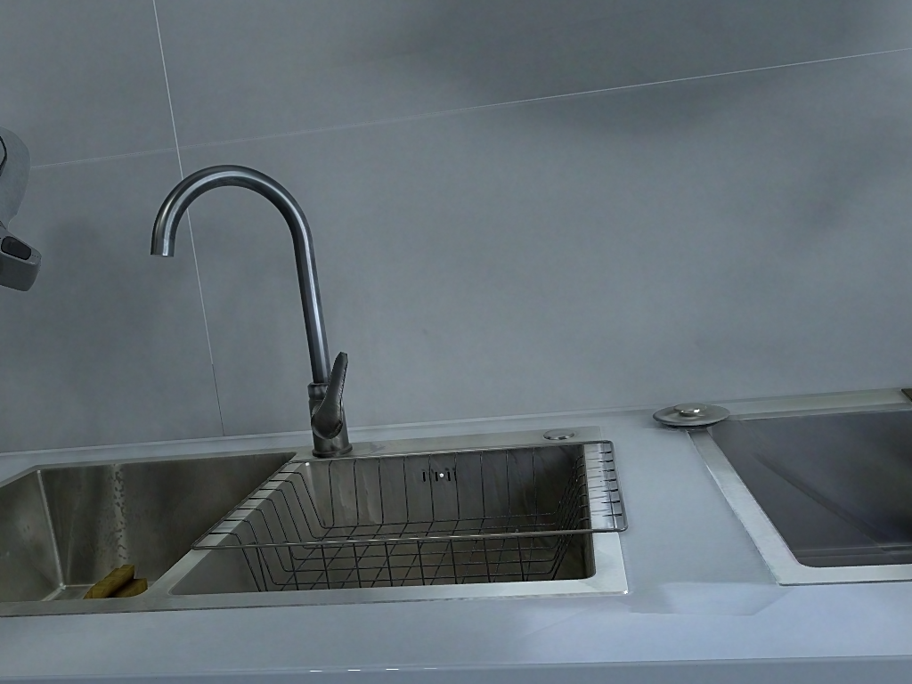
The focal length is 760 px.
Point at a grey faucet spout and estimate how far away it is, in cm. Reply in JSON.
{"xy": [311, 309], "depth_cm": 92.6}
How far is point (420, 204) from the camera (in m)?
1.00
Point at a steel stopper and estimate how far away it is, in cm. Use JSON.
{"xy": [671, 418], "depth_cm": 91.4}
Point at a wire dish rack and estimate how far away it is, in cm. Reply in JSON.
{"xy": [252, 545], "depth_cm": 68.4}
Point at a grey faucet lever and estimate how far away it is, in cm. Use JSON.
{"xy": [322, 427], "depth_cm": 89.1}
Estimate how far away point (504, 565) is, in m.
0.92
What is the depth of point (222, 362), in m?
1.08
